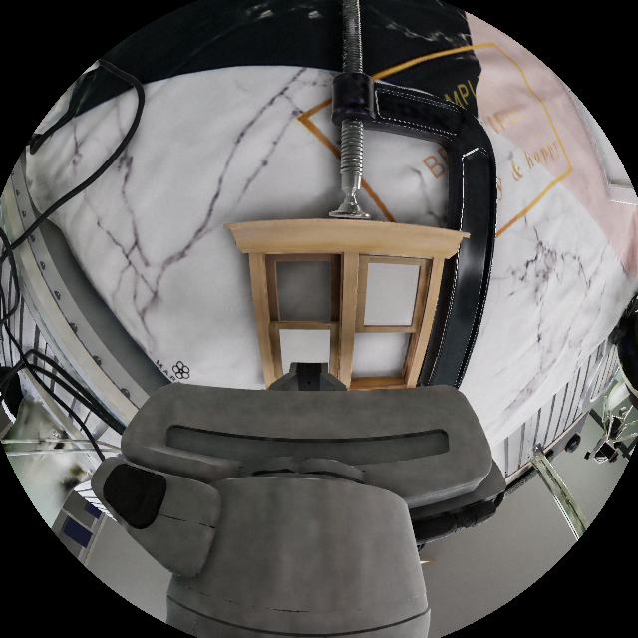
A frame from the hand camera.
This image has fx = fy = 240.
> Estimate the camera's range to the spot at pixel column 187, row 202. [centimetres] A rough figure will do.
15 centimetres
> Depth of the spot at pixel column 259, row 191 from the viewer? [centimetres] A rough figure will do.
15 centimetres
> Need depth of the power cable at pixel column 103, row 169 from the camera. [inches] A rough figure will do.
4 inches
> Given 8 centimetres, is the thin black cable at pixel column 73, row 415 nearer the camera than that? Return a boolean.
false
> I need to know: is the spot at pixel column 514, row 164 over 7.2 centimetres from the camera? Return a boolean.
true
